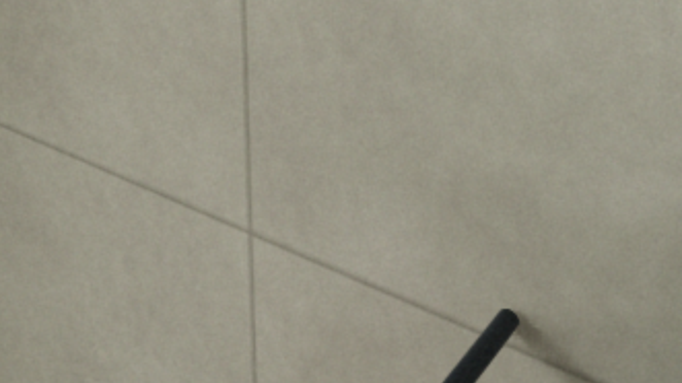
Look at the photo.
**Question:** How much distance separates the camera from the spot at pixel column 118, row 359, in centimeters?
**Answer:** 153.1 centimeters

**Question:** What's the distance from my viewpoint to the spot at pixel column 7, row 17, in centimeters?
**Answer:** 145.2 centimeters

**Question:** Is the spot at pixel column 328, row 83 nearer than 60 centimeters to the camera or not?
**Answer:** no

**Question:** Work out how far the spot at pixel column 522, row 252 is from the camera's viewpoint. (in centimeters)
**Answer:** 103.0 centimeters

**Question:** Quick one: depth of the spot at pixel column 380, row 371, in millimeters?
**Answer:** 1206 millimeters

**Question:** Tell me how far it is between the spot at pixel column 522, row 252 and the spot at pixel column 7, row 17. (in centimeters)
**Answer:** 73.8 centimeters

